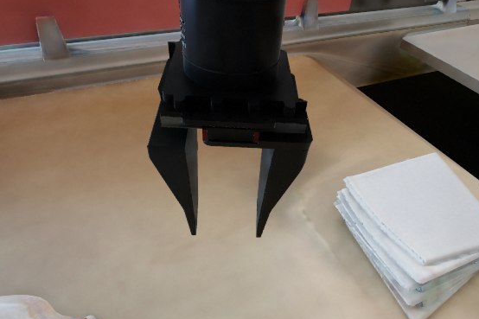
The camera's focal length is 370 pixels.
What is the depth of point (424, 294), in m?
0.44
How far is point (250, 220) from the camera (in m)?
0.53
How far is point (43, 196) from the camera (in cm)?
53.3
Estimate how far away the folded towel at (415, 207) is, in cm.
45.7
